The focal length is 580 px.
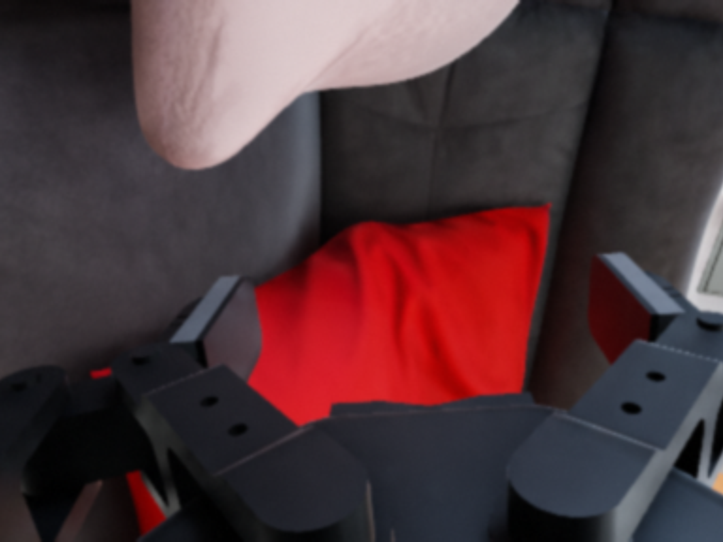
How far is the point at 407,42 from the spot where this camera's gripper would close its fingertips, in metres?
0.16

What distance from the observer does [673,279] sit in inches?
28.28

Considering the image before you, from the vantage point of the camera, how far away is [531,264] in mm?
697

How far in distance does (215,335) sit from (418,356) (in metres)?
0.48

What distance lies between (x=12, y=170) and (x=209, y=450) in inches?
8.94

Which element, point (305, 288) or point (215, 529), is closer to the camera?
point (215, 529)

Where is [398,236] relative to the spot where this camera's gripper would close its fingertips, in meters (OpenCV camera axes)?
(0.021, -0.040, 0.429)

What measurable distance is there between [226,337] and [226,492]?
0.07m

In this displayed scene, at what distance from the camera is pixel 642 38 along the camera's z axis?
0.63 metres

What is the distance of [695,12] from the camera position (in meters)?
0.62

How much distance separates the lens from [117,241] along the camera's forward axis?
0.986 ft

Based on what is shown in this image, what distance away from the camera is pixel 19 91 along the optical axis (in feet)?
0.82

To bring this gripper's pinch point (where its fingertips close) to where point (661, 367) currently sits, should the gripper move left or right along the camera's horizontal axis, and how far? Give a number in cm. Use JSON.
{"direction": "right", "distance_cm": 2.6}

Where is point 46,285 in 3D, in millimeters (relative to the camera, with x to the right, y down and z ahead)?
(-140, 6, 273)

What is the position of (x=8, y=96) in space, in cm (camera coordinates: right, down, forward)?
(-14.2, -7.0, 24.8)

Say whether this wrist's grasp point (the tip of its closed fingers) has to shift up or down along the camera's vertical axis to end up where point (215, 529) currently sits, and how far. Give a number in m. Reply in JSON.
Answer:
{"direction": "down", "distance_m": 0.024}

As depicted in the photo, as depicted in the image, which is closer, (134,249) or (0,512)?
(0,512)

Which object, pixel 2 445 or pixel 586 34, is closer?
pixel 2 445

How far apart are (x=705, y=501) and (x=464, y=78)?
2.025 ft

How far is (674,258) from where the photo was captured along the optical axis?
70.4cm

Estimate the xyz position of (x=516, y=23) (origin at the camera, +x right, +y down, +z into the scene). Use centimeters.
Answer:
(16.8, -26.7, 61.7)

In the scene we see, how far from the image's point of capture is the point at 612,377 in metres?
0.08

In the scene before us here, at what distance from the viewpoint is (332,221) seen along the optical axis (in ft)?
2.21

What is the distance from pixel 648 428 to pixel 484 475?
20 millimetres

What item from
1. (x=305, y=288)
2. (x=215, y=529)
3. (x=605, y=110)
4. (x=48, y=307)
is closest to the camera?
(x=215, y=529)

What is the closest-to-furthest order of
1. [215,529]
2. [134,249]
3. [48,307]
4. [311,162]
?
[215,529], [48,307], [134,249], [311,162]

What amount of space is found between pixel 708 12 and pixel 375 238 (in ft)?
1.50
